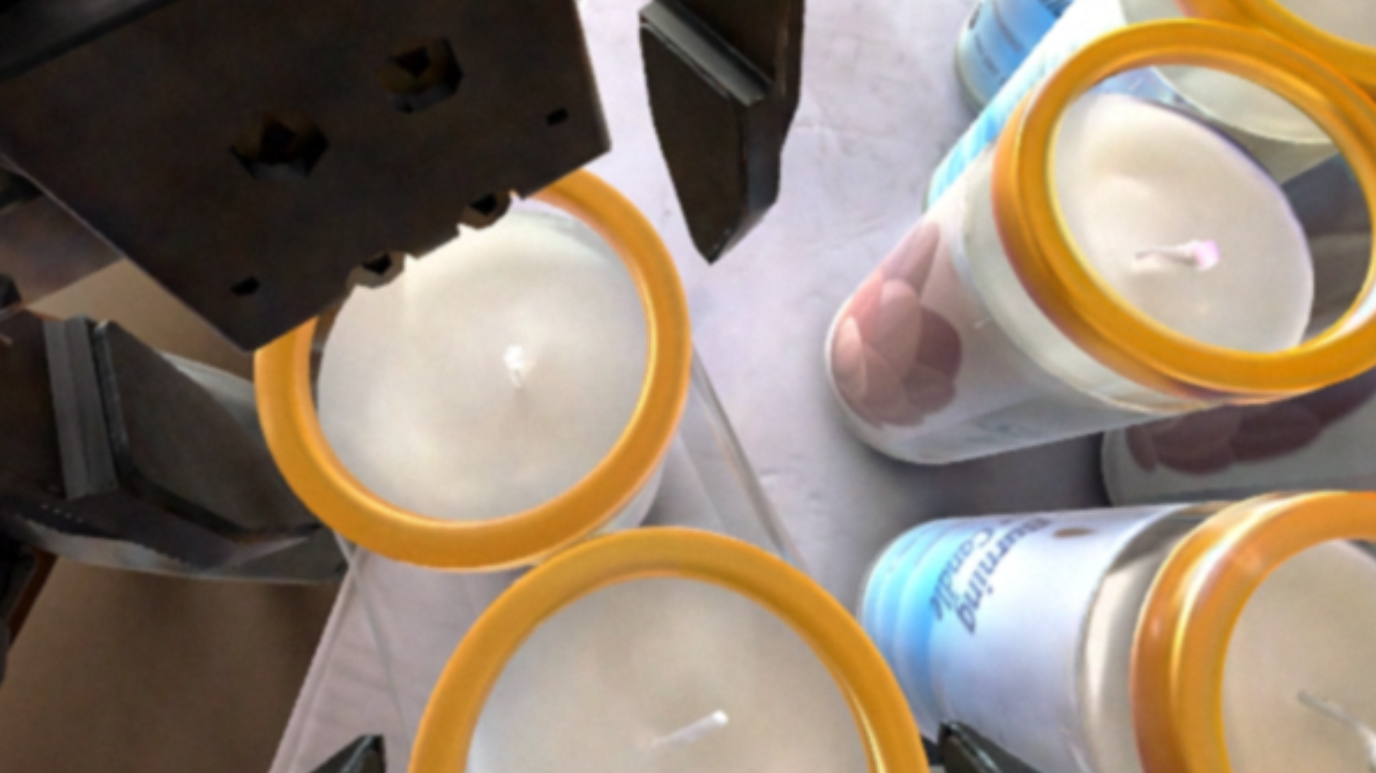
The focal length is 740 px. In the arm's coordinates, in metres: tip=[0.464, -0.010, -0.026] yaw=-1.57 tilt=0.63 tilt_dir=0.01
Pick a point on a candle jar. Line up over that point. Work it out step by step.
Candle jar: at (1277, 243)
Where the gripper would land: (656, 722)
Offset right in the image ~ 0.125 m
Offset up in the image ~ 0.084 m
Image right, in the arm's axes = (cos(yaw), sin(yaw)) = (cos(-1.57), sin(-1.57)) = (0.001, -1.000)
Image up, in the arm's axes = (-sin(yaw), cos(yaw)) = (1.000, 0.001)
Move = offset right * image right + offset up * image up = 0.125 * (0.001, -1.000) + 0.084 * (1.000, 0.001) = (0.084, -0.125) m
New position = tip + move = (0.464, -0.010) + (0.084, -0.125) = (0.548, -0.135) m
Length of the move = sqrt(0.084**2 + (-0.125)**2) = 0.151 m
Already lined up (within 0.02 m)? 0.151 >= 0.02, so no
